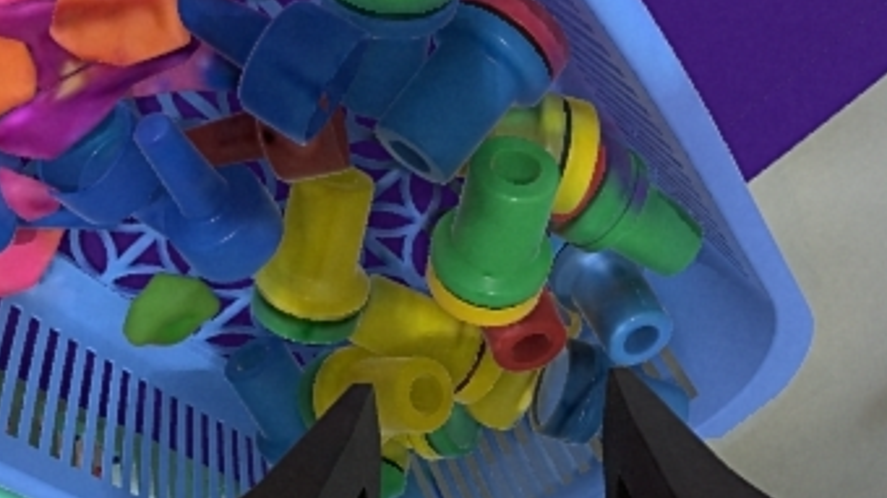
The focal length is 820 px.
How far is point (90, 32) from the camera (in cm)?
11.2
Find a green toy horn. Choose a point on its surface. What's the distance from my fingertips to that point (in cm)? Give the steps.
Where the fingertips would meet: pixel (489, 410), depth ≈ 11.4 cm
Green toy horn: pixel (504, 272), depth ≈ 14.4 cm
Forward = object depth − fingertip depth = 14.4 − 11.4 = 3.0 cm
Right of the fingertips ≈ 0.3 cm
Down from the fingertips ≈ -1.8 cm
Distance = √(forward² + right² + down²) = √(3.0² + 0.3² + (-1.8)²) = 3.5 cm
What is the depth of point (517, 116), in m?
0.15
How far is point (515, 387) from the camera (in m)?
0.19
